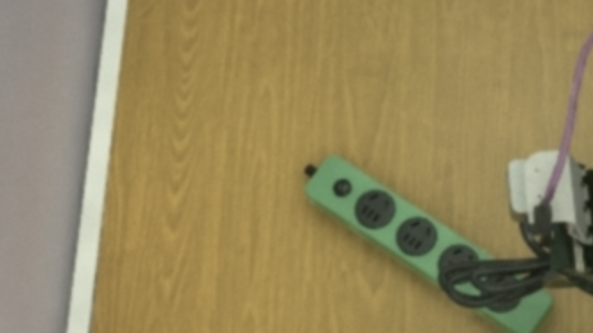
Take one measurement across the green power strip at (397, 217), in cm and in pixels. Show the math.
Physical span ≈ 4.9 cm
Endpoints: (378, 247), (408, 201)
Apparent span = √((408 - 378)² + (247 - 201)²) = 55 px
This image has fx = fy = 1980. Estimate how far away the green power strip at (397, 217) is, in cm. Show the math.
Depth = focal length · physical span / apparent span = 1980 · 4.9 / 55 = 176.4 cm
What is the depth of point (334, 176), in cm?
175.0
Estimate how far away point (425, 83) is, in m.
1.803
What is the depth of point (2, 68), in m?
1.617
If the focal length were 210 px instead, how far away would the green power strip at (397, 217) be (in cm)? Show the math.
Depth = focal length · physical span / apparent span = 210 · 4.9 / 55 = 18.7 cm
